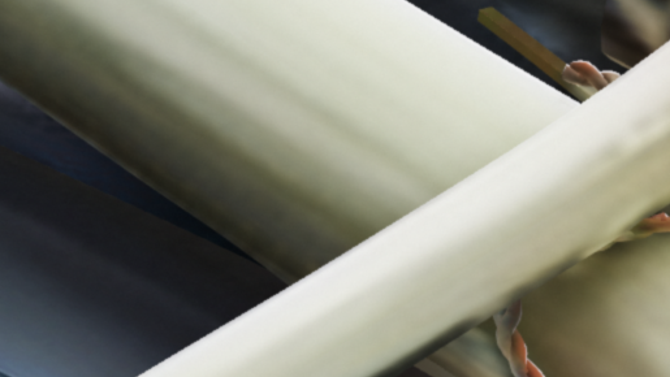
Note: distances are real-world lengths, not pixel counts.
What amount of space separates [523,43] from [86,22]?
0.077m

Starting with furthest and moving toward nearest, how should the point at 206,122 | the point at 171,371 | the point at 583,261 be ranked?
the point at 206,122, the point at 583,261, the point at 171,371

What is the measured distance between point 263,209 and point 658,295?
0.173 feet

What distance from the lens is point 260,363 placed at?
1.208 feet

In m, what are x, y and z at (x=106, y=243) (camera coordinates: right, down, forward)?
(-0.027, 0.007, 0.439)

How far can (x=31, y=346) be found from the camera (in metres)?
0.419

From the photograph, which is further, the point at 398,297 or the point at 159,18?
the point at 159,18

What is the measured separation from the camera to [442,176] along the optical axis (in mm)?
411

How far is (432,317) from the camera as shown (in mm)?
378

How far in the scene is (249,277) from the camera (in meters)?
0.436

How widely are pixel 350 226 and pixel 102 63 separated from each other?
40 mm

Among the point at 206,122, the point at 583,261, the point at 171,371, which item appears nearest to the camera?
the point at 171,371

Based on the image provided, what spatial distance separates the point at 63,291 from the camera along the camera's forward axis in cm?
42.9

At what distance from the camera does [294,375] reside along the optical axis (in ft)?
1.211

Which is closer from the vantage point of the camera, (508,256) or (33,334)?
(508,256)

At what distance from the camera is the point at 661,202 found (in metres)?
0.393

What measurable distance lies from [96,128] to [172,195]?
0.012m

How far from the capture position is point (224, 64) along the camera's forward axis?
42.6 cm

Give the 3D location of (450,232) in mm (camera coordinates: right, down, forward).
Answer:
(12, 4, 381)

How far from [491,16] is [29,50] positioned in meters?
0.080

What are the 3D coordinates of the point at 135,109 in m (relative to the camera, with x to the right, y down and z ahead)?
(-0.023, -0.009, 0.433)
